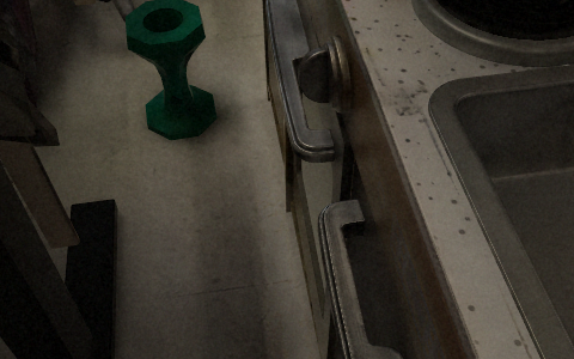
Order the green stand at (x=169, y=116) and the point at (x=124, y=309) by distance to the camera: which is closest?
Answer:
The point at (x=124, y=309).
Distance from the green stand at (x=169, y=116) to the point at (x=108, y=64)?
Answer:
Approximately 9.6 in.
Give me the range from the camera to the point at (x=464, y=184).
Answer:
Approximately 12.7 in.
